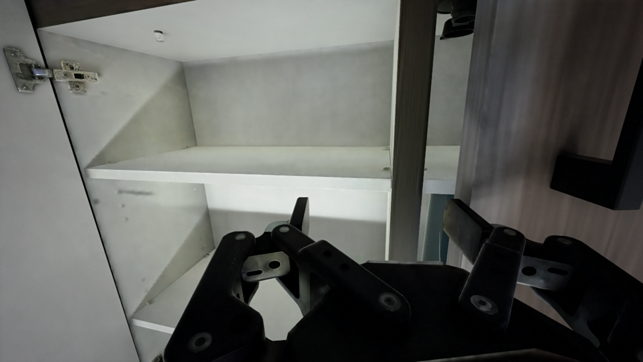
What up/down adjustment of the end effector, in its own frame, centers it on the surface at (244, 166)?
down by 0.051 meters
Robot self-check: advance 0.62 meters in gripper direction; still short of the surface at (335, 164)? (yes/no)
no
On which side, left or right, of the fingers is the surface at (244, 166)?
left
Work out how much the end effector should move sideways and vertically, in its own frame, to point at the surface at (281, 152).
left by 0.140 meters; down by 0.059 meters
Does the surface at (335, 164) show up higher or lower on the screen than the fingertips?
higher
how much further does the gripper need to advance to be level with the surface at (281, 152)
approximately 0.406 meters
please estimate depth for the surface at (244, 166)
approximately 0.437 meters
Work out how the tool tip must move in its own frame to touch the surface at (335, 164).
left by 0.018 meters; down by 0.045 meters; forward by 0.253 meters
